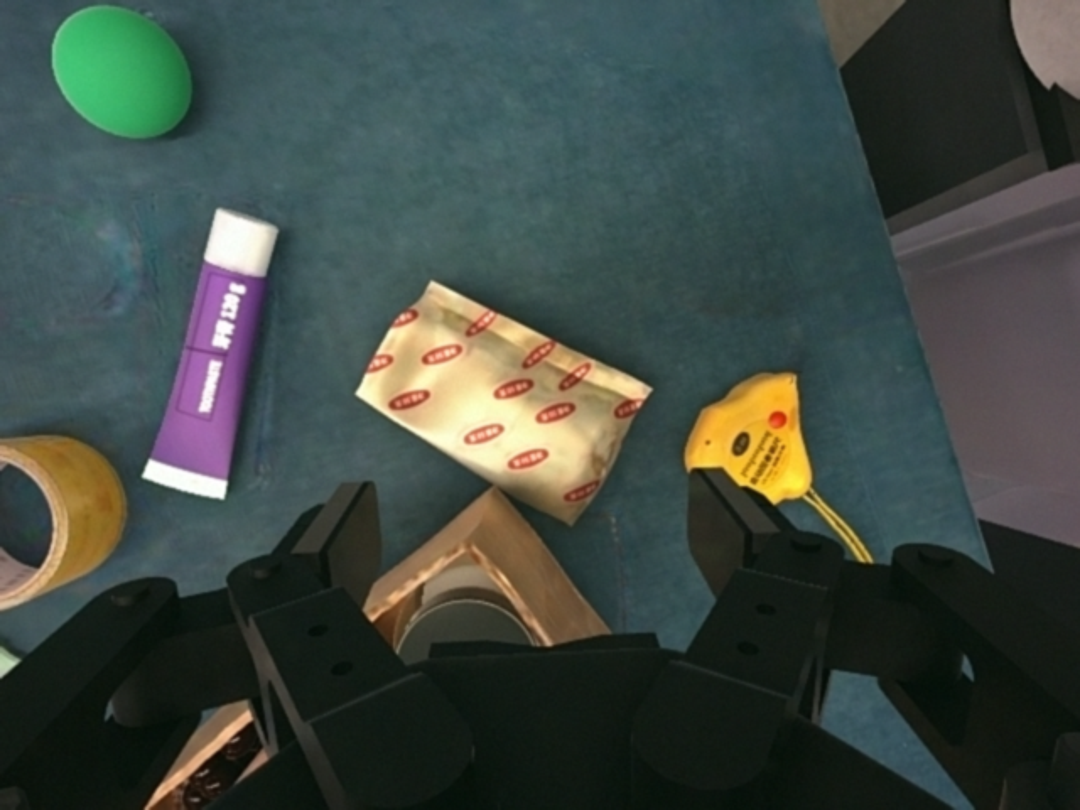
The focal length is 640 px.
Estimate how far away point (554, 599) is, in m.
0.301
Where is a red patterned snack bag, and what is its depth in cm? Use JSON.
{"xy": [540, 442], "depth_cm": 36.2}
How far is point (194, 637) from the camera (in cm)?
9.7
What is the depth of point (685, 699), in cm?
6.2
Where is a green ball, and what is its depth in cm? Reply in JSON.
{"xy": [112, 80], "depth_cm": 32.8}
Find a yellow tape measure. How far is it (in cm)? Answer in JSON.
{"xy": [750, 451], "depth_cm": 36.0}
